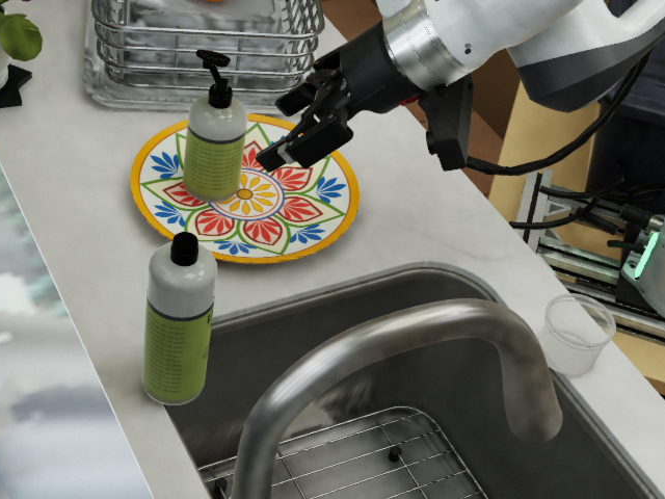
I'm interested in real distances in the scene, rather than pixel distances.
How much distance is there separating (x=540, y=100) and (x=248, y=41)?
0.537m

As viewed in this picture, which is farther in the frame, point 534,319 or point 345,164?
point 345,164

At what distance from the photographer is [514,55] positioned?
993mm

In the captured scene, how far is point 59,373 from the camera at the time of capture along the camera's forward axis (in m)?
0.646

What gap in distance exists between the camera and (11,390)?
0.632 metres

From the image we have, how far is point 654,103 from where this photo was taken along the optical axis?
1545 mm

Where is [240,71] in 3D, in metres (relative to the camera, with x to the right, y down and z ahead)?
(-0.119, -0.230, 1.387)

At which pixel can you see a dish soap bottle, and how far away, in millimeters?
[195,285], 944 millimeters

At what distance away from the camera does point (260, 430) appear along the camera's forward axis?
66.9cm

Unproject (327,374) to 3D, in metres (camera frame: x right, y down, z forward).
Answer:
(-0.003, 0.075, 0.647)

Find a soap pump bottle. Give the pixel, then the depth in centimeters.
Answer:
(227,142), 121.1 centimeters

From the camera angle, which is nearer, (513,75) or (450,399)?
(450,399)

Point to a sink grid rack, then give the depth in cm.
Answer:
[395,452], 134.7 cm

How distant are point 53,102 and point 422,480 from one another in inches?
26.51

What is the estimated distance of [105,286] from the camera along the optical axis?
3.801ft

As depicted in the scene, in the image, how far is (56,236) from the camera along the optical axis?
3.946ft

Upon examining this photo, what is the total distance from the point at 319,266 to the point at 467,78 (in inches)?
11.79

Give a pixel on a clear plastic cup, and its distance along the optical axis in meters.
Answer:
[576,317], 1.192 meters

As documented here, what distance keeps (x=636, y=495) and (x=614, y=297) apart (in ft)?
1.490

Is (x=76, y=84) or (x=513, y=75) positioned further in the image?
(x=513, y=75)

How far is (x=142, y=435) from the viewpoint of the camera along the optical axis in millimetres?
1026
